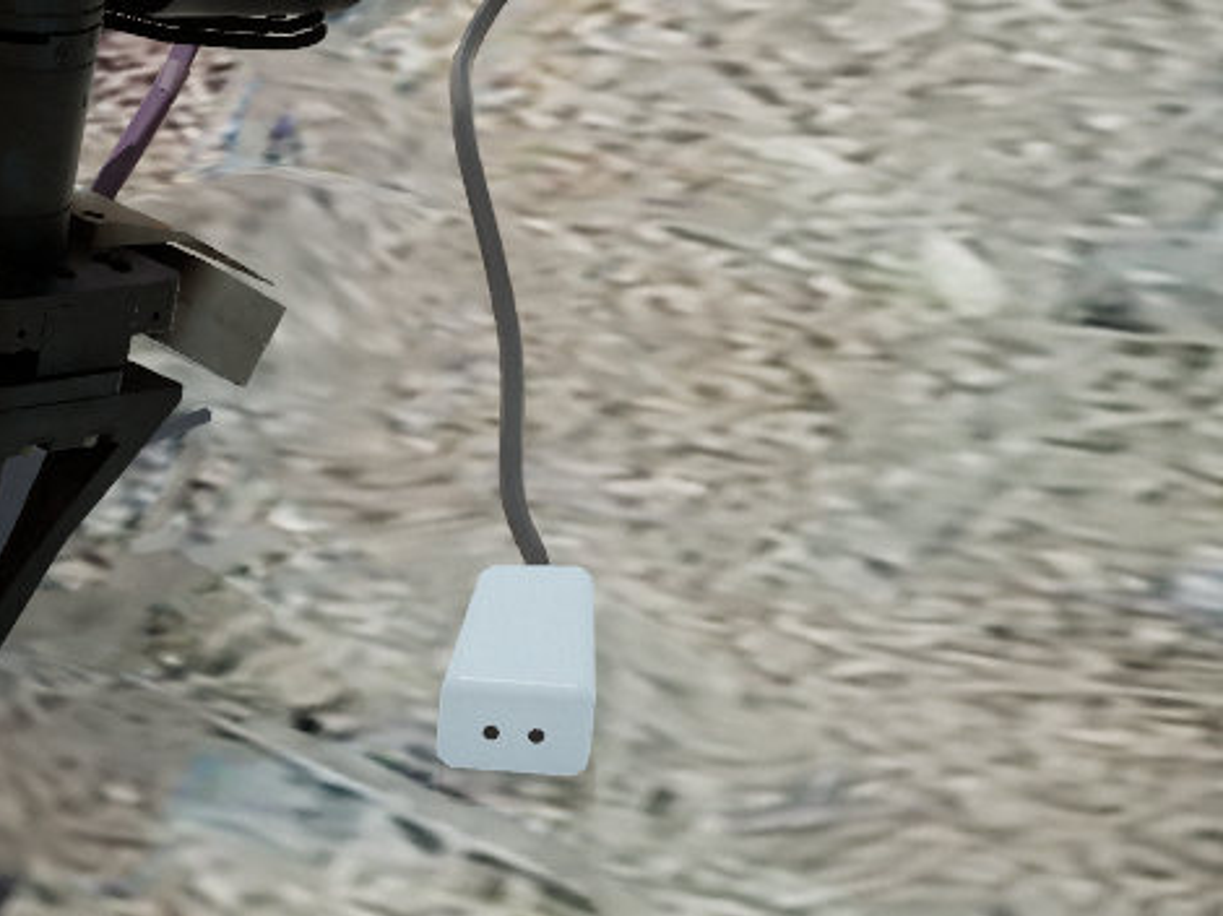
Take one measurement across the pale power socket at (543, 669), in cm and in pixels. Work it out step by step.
Actual span ~ 3.5 cm
Edge pixels: (450, 663), (595, 673)
Span in pixels = sqrt((595 - 450)**2 + (673 - 663)**2) = 145 px
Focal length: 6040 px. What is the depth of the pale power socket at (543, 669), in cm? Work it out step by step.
Distance = focal length * actual span / span in pixels = 6040 * 3.5 / 145 = 145.8 cm
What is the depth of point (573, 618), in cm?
147.9
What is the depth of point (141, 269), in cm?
144.2
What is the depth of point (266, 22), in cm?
147.2
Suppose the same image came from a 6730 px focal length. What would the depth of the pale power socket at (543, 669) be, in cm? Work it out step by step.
Distance = focal length * actual span / span in pixels = 6730 * 3.5 / 145 = 162.4 cm
